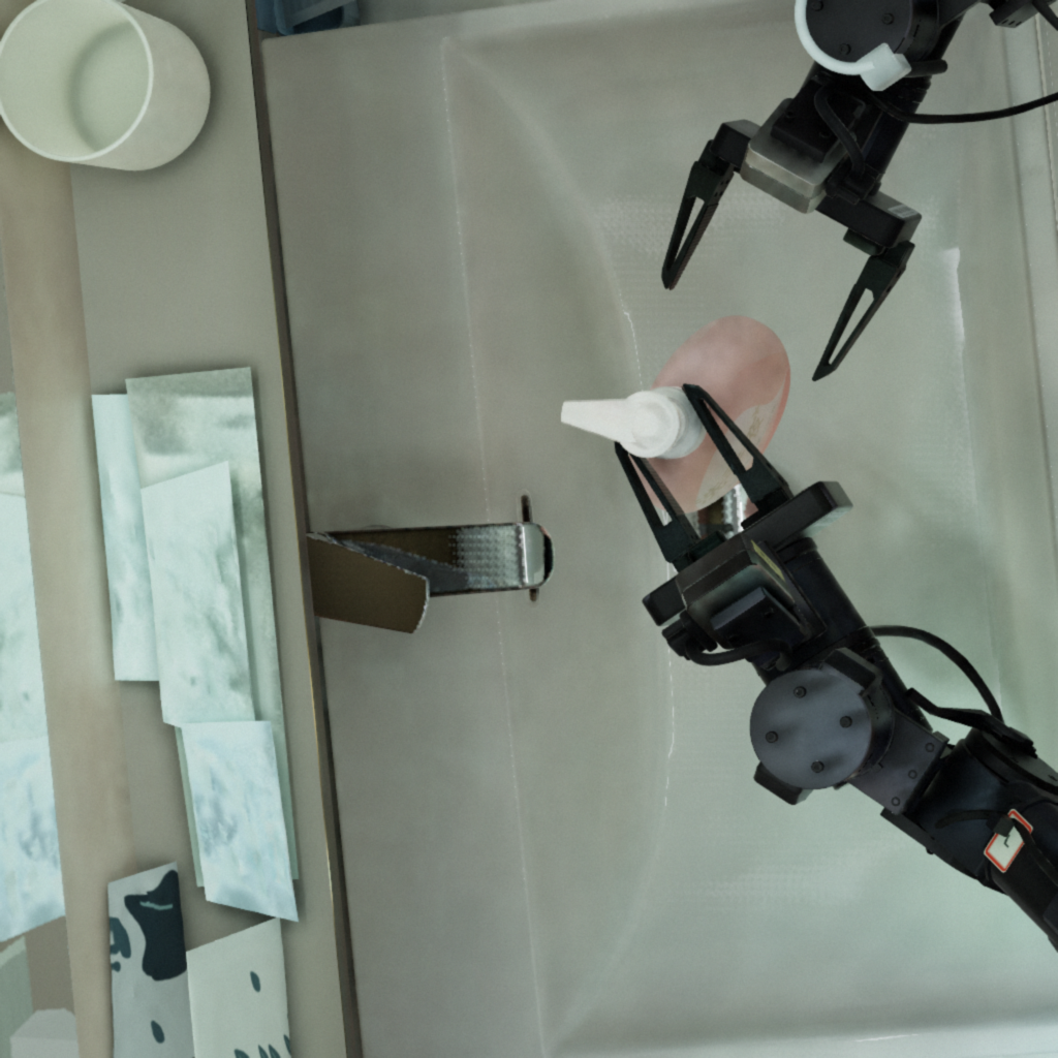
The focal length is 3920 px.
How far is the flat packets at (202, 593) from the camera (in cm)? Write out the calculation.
Physical span ≈ 4.5 cm
Edges: (153, 599), (241, 590)
Span in pixels = sqrt((241 - 153)^2 + (599 - 590)^2) = 88 px
Distance = focal length * physical span / span in pixels = 3920 * 4.5 / 88 = 200.5 cm
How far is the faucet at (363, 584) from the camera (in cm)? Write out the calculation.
Physical span ≈ 3.6 cm
Edges: (357, 623), (369, 555)
Span in pixels = sqrt((369 - 357)^2 + (623 - 555)^2) = 69 px
Distance = focal length * physical span / span in pixels = 3920 * 3.6 / 69 = 204.5 cm
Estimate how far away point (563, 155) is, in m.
2.220
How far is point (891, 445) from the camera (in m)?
2.215
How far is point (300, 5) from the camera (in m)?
2.218
